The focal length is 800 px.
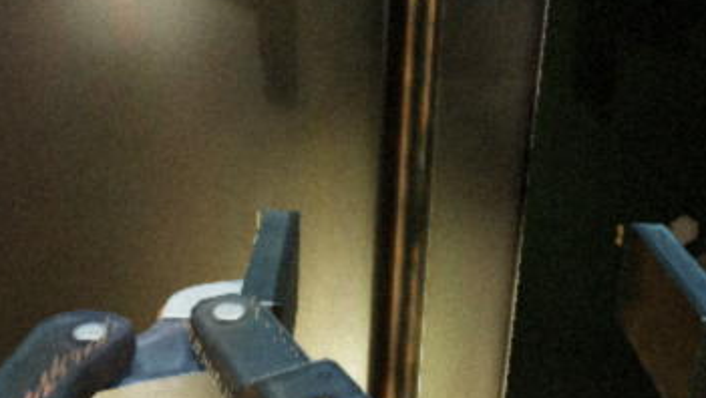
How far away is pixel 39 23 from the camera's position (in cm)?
18.3

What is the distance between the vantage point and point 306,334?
21.4cm

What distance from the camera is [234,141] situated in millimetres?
194

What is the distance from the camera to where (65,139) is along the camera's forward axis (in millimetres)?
194

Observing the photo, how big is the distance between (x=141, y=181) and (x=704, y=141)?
13.2 cm

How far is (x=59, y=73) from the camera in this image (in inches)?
7.40

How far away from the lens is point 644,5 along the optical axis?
177 millimetres

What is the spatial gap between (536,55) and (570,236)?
0.078 meters

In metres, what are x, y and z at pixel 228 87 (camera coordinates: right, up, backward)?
(-0.029, 0.027, -0.189)

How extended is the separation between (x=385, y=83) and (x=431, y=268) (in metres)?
0.052

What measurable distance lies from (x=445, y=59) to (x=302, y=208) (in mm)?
72

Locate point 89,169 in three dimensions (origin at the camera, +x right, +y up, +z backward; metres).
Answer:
(-0.064, 0.007, -0.197)

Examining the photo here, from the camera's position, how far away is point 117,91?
0.190 metres

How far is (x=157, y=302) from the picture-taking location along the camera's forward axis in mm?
211

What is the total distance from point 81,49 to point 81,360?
0.333 feet

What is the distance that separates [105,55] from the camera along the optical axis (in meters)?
0.186

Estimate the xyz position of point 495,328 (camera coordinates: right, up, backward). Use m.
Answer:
(0.029, -0.026, -0.162)
